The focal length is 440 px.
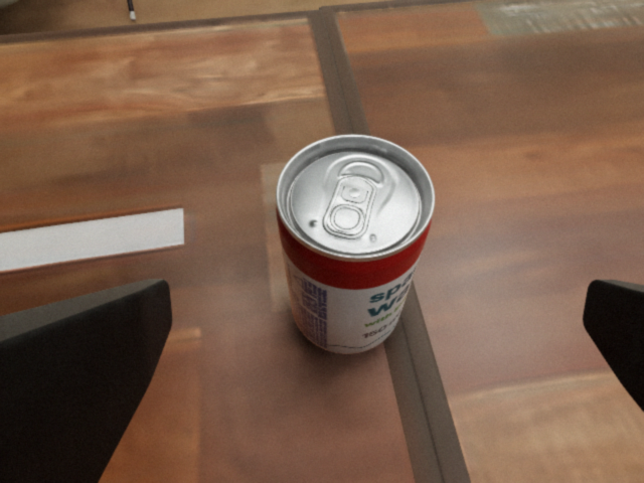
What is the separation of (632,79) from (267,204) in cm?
27.6

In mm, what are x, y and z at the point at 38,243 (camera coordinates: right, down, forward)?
(-152, 1, 236)

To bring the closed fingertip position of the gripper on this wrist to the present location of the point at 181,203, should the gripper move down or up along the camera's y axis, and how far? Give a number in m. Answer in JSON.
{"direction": "up", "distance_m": 0.035}

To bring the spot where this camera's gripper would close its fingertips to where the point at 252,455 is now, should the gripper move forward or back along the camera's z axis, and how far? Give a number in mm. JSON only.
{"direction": "forward", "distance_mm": 88}

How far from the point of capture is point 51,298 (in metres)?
0.219

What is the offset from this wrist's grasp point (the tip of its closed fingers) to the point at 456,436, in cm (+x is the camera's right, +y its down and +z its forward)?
(4.5, 6.8, 9.2)

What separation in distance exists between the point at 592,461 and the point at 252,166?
22.2cm

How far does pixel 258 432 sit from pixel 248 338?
1.65 inches

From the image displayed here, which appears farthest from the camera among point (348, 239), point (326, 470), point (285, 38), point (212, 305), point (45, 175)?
point (285, 38)

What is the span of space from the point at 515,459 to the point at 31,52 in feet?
1.322

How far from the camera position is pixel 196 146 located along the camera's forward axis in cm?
27.6

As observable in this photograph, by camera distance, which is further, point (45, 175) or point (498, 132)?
point (498, 132)

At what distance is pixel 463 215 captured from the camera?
0.248 meters

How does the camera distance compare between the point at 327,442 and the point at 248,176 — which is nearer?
the point at 327,442

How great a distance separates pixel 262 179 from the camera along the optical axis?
0.858 ft

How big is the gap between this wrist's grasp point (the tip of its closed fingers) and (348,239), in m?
0.046

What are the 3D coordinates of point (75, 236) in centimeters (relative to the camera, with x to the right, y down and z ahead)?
(-13.3, -0.2, 23.9)

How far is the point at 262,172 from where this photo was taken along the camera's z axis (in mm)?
265

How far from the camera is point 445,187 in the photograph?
0.849 feet

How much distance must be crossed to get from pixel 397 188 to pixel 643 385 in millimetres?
88

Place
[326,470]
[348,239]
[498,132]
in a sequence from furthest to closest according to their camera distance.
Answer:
[498,132], [326,470], [348,239]

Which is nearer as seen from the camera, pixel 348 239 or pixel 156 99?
pixel 348 239

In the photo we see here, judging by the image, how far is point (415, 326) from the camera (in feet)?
0.692

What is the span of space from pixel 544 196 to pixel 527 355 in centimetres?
10.0

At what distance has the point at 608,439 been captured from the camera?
18.5 cm

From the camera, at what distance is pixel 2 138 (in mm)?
279

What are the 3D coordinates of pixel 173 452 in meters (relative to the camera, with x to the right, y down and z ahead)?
(-0.061, 0.087, 0.181)
